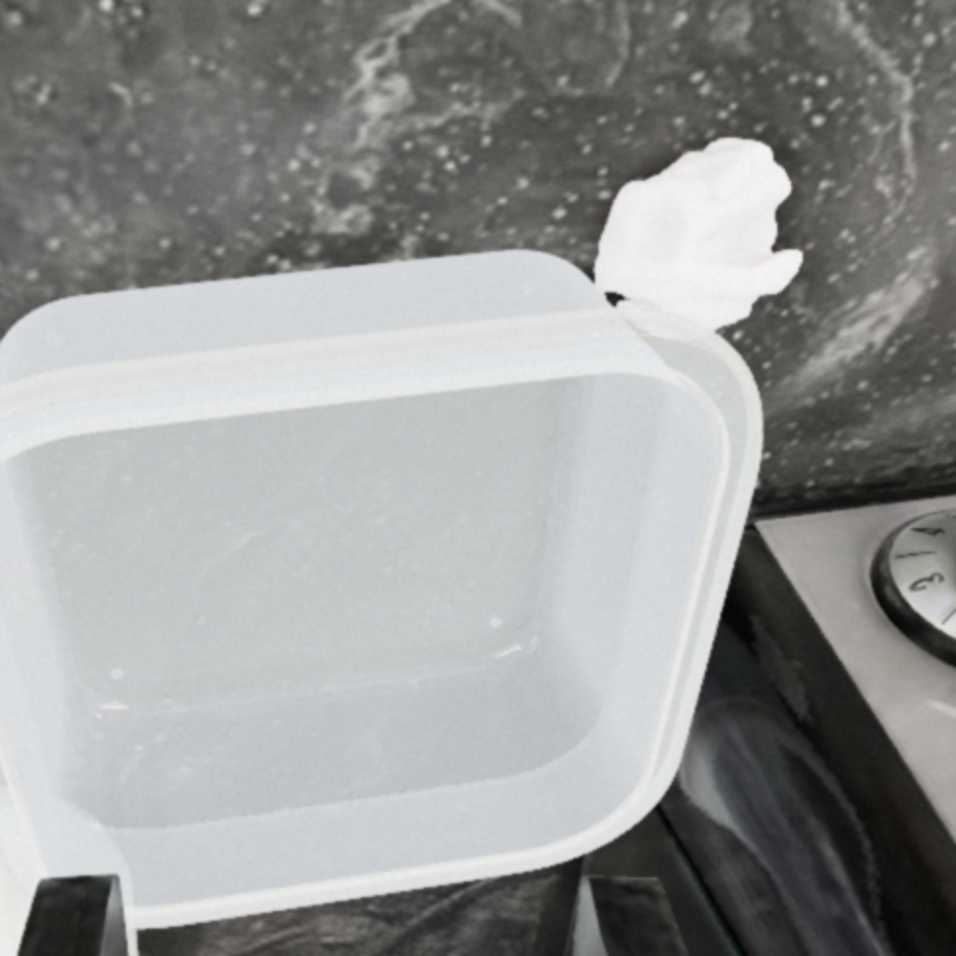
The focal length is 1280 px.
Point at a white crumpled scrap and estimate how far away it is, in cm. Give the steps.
Pixel: (688, 252)
Opposite edges: (661, 172), (738, 321)
Span in pixels = sqrt((738 - 661)^2 + (321 - 172)^2) = 168 px
Physical span: about 3.3 cm
Depth = focal length * physical span / span in pixels = 1280 * 3.3 / 168 = 25.1 cm
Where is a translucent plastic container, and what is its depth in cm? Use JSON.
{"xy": [519, 491], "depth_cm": 29.5}
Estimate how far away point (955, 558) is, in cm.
27.3
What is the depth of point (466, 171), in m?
0.241
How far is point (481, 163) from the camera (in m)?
0.240
